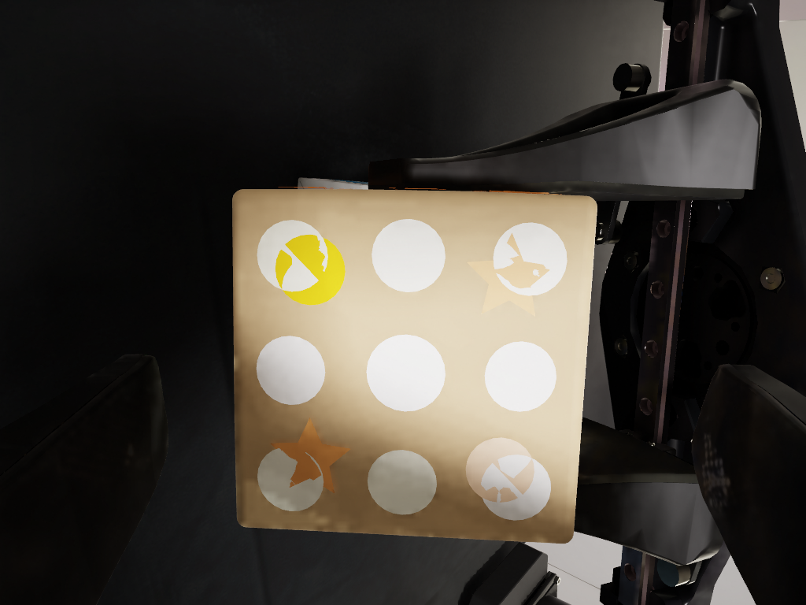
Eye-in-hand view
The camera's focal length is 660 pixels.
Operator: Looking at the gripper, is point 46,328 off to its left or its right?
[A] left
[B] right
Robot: A
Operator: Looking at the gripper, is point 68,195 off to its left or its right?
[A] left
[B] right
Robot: A
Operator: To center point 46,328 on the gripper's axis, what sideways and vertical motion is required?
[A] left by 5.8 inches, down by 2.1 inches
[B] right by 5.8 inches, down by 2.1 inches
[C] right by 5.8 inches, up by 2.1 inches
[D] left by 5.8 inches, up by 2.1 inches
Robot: A
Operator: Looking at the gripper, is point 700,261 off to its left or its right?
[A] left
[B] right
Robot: B
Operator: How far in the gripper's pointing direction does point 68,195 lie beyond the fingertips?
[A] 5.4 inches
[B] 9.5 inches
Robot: A
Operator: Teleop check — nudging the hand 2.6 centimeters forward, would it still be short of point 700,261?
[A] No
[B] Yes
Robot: B
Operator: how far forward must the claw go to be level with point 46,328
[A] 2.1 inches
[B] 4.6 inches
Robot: B
